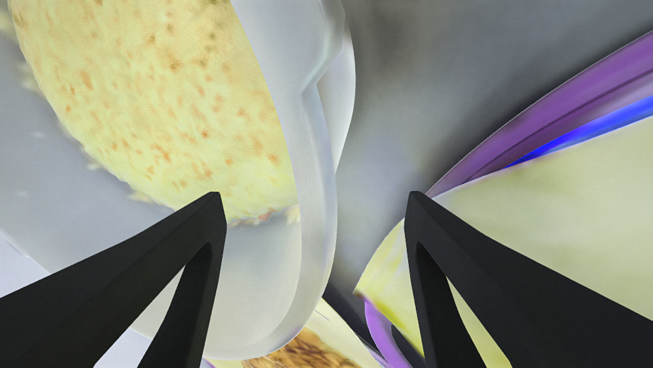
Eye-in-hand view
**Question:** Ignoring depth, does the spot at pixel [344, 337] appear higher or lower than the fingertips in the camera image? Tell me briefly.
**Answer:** In the camera image, the spot at pixel [344, 337] appears lower than the fingertips.

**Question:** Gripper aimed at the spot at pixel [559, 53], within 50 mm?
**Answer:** No

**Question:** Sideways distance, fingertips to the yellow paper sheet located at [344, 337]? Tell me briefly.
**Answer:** It's 19 mm right.

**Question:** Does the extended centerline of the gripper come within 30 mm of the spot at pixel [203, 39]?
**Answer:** No

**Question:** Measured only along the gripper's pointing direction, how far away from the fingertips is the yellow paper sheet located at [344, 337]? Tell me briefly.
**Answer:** 90 mm or so.

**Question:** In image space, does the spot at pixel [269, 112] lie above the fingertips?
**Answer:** Yes.

